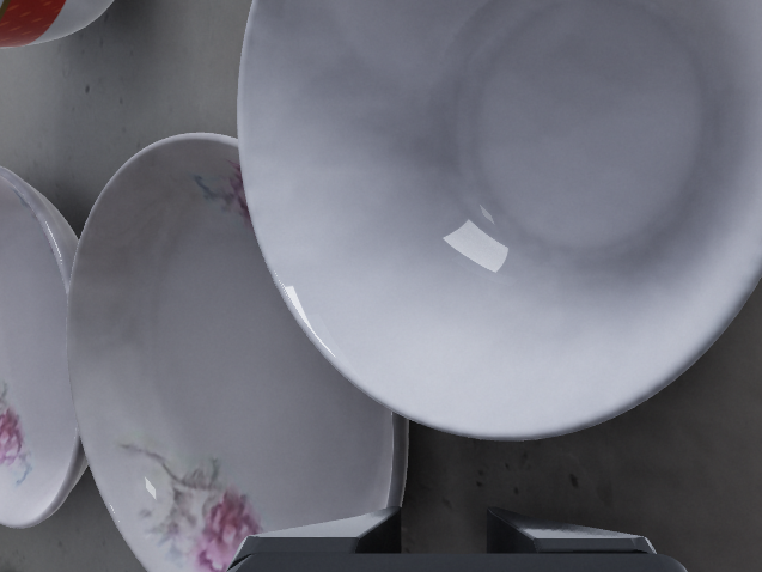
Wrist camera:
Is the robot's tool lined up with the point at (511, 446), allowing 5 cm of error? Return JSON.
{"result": true}
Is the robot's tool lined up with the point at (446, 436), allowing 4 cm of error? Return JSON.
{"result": true}
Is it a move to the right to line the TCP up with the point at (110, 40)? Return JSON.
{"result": false}
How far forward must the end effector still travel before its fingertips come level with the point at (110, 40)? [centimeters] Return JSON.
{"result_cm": 12.0}
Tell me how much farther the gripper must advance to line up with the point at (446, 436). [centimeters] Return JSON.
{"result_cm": 2.1}
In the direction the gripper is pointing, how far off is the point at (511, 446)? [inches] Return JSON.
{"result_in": 0.3}
